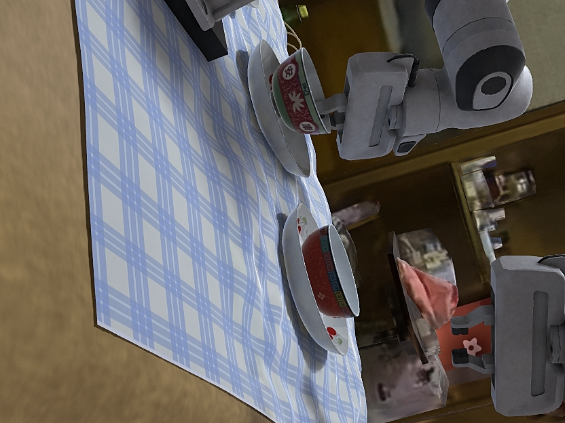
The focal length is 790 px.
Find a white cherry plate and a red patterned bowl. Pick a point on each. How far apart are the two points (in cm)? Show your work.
White cherry plate: at (333, 329), depth ≈ 99.7 cm
Red patterned bowl: at (293, 110), depth ≈ 100.3 cm
Difference across the image ≈ 28.2 cm
Depth difference = 100.3 - 99.7 = 0.6 cm
Straight-line distance = √(difference across the image² + depth difference²) = √(28.2² + 0.6²) = 28.2 cm
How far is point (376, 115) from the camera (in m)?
1.080
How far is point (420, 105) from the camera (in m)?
1.049
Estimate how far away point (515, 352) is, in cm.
89.2
